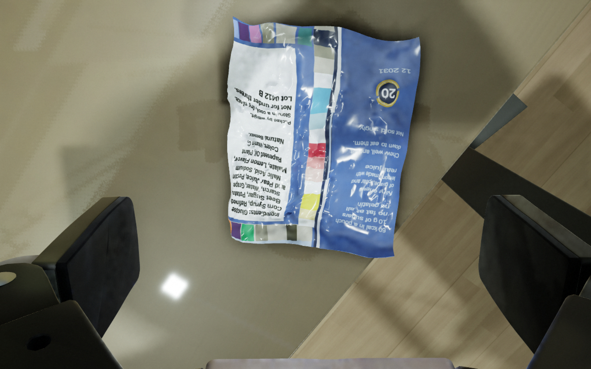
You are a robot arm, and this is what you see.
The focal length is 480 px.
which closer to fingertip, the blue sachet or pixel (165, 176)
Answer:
The blue sachet.
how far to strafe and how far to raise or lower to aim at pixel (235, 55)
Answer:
2.4 cm left, 4.3 cm up.
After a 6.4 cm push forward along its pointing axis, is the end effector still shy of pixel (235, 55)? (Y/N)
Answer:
N.
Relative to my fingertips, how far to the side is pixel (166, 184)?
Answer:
5.2 cm left.
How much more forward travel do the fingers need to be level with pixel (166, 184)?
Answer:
4.9 cm.
